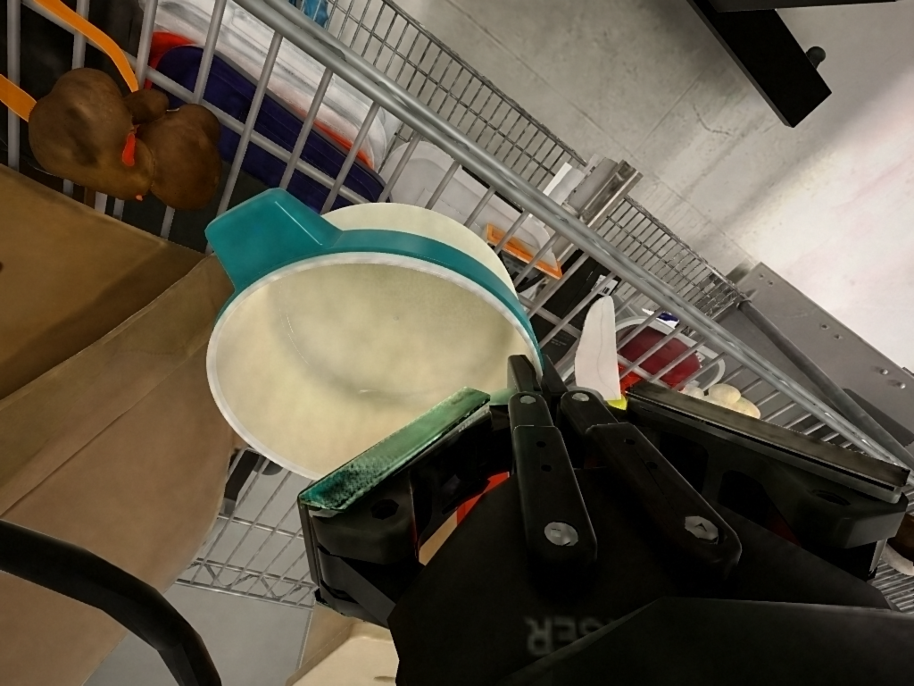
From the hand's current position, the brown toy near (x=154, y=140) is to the left.
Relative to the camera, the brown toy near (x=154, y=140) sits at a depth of 14.9 cm.
